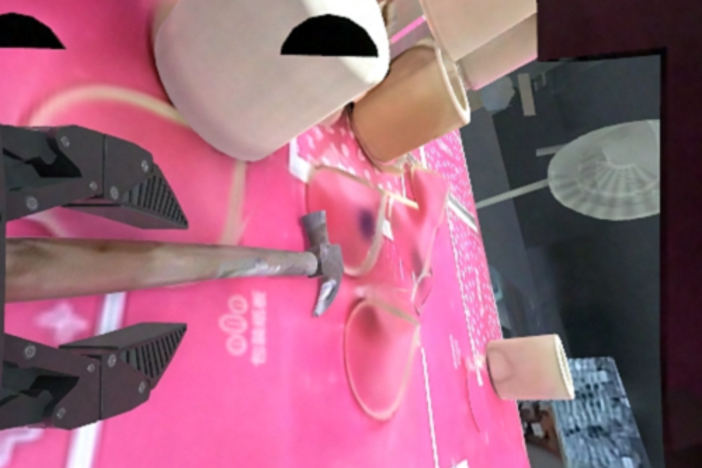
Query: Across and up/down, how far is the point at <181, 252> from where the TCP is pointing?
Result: 0.2 cm to the right; 1.5 cm up
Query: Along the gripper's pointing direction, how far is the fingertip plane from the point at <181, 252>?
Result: approximately 1.5 cm
